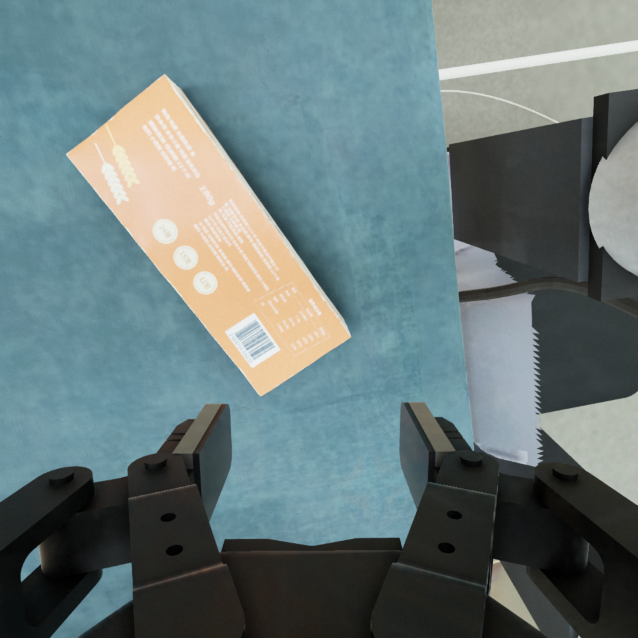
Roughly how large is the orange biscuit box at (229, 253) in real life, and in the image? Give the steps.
Actual size ~ 22.3 cm
Edge pixels: (116, 113), (315, 360)
Size in pixels = sqrt((315 - 116)**2 + (360 - 113)**2) = 317 px
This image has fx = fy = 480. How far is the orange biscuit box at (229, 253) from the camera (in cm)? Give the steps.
Depth = focal length * actual size / size in pixels = 480 * 22.3 / 317 = 33.8 cm
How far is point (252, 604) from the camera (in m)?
0.068
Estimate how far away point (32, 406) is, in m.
0.424
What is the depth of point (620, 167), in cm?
37.4
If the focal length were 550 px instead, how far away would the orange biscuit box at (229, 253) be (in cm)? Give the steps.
Depth = focal length * actual size / size in pixels = 550 * 22.3 / 317 = 38.7 cm
